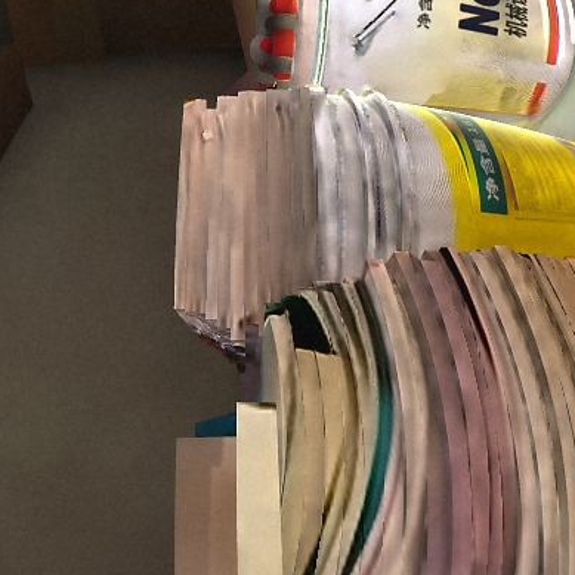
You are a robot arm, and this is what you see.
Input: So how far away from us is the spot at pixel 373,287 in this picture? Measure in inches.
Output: 10.6 inches
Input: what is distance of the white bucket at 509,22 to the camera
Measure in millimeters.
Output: 489 millimeters
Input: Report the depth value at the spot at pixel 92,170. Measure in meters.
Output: 1.685 meters
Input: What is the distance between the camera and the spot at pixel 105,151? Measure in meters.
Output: 1.760 meters
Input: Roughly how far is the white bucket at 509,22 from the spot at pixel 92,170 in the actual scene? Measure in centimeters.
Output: 157.9 centimeters
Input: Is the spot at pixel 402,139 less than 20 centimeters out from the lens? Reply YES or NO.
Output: NO
